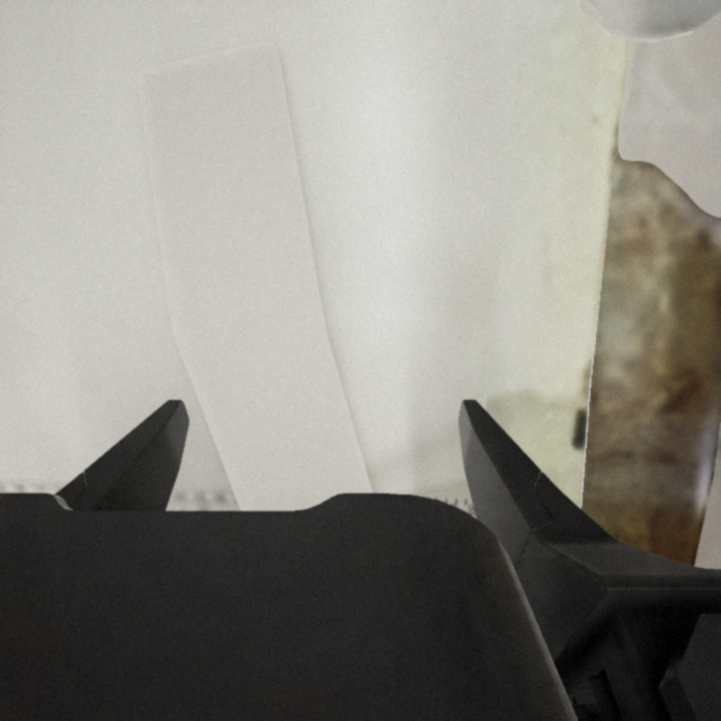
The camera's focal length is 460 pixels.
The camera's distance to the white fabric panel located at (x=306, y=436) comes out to 0.229 m.
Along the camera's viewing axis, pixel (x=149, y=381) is 0.226 m out.
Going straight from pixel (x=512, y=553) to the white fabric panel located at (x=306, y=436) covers 0.136 m.
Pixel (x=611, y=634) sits 0.077 m from the camera.
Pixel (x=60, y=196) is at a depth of 0.212 m.
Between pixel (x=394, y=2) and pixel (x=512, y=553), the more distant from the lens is pixel (x=394, y=2).
